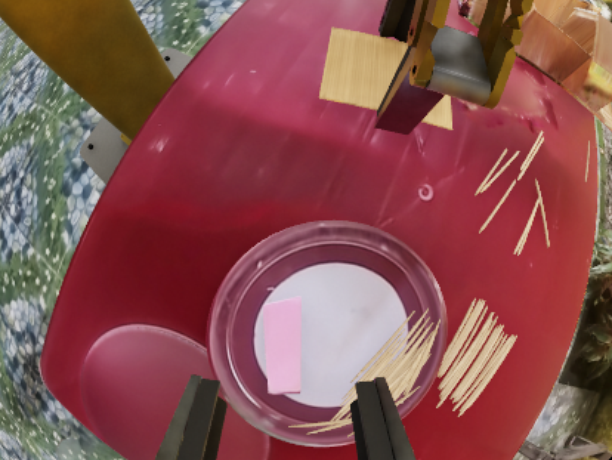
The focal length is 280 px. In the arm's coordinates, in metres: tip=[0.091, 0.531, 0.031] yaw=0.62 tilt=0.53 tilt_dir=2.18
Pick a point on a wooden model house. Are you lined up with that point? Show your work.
Wooden model house: at (587, 71)
Where the gripper would land: (289, 358)
Error right in the picture ≈ 0.320 m
Error up in the picture ≈ 0.223 m
Picture right, in the arm's axes = (cos(yaw), sin(yaw)) = (cos(0.62), sin(0.62)) = (0.814, 0.581)
Picture up, in the arm's axes = (-sin(yaw), cos(yaw)) = (-0.581, 0.814)
Move = error right × picture right + error up × picture up = 0.320 × (0.814, 0.581) + 0.223 × (-0.581, 0.814) = (0.131, 0.367) m
Goal = tip + move = (0.091, 0.531) + (0.131, 0.367) = (0.222, 0.898) m
Distance to move = √(0.131² + 0.367²) = 0.390 m
Lined up (within 0.02 m)? 0.390 ≥ 0.02, so no
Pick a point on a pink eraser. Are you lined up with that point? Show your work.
Pink eraser: at (278, 337)
Where the gripper would land: (289, 358)
Error right in the picture ≈ -0.006 m
Error up in the picture ≈ 0.012 m
Picture right, in the arm's axes = (cos(yaw), sin(yaw)) = (cos(0.62), sin(0.62)) = (0.814, 0.581)
Picture up, in the arm's axes = (-sin(yaw), cos(yaw)) = (-0.581, 0.814)
Move = error right × picture right + error up × picture up = -0.006 × (0.814, 0.581) + 0.012 × (-0.581, 0.814) = (-0.012, 0.006) m
Goal = tip + move = (0.091, 0.531) + (-0.012, 0.006) = (0.079, 0.537) m
Distance to move = √((-0.012)² + 0.006²) = 0.013 m
Lined up (within 0.02 m)? 0.013 < 0.02, so yes
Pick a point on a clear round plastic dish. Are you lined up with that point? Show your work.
Clear round plastic dish: at (351, 314)
Where the gripper would land: (289, 358)
Error right in the picture ≈ 0.036 m
Error up in the picture ≈ 0.023 m
Picture right, in the arm's axes = (cos(yaw), sin(yaw)) = (cos(0.62), sin(0.62)) = (0.814, 0.581)
Picture up, in the arm's axes = (-sin(yaw), cos(yaw)) = (-0.581, 0.814)
Move = error right × picture right + error up × picture up = 0.036 × (0.814, 0.581) + 0.023 × (-0.581, 0.814) = (0.016, 0.040) m
Goal = tip + move = (0.091, 0.531) + (0.016, 0.040) = (0.107, 0.571) m
Distance to move = √(0.016² + 0.040²) = 0.043 m
Lined up (within 0.02 m)? 0.043 ≥ 0.02, so no
